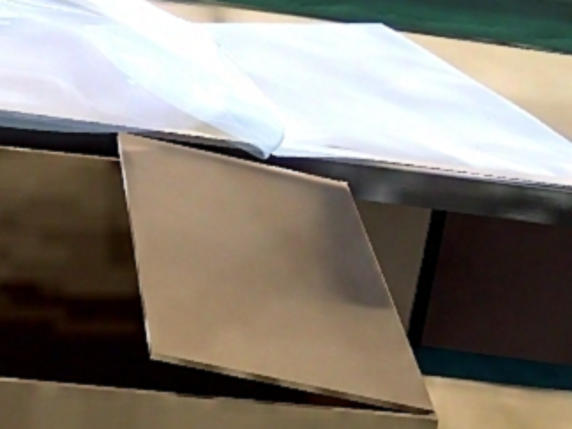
**Question:** Kindly provide the distance between the spot at pixel [459, 408] and the spot at pixel [120, 410]. Give it in feet. Format: JSON
**Answer:** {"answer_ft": 1.6}

**Question:** What's the z-distance of the spot at pixel [459, 408] from the camera (feet)? Format: JSON
**Answer:** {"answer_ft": 6.3}

**Question:** Of the two, the spot at pixel [493, 39] and the spot at pixel [69, 345], which one is farther back? Format: JSON
**Answer:** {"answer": "spot at pixel [493, 39]"}

**Question:** the depth at the spot at pixel [346, 232] (feet)? Format: JSON
**Answer:** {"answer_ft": 6.0}

**Question:** Find the depth of the spot at pixel [263, 415]. Give it in feet. Format: JSON
**Answer:** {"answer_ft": 5.0}

